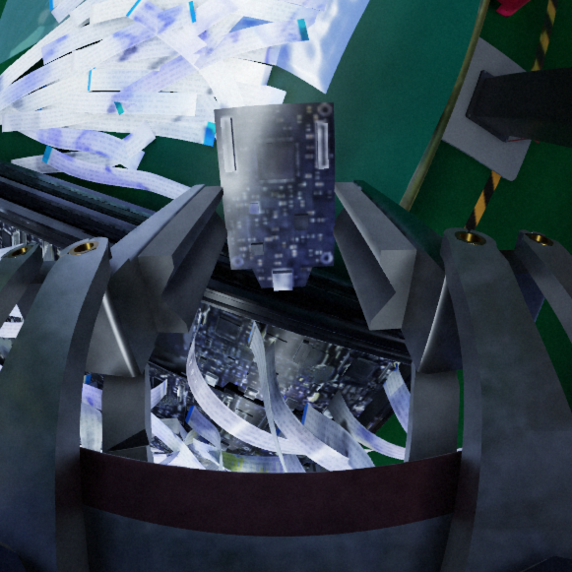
How far off is the circuit board near (291, 175) from whoever took this picture?
10 centimeters

Depth to the surface at (465, 330), please.
3 centimeters

Let me know the depth of the surface at (349, 391).
20 centimeters

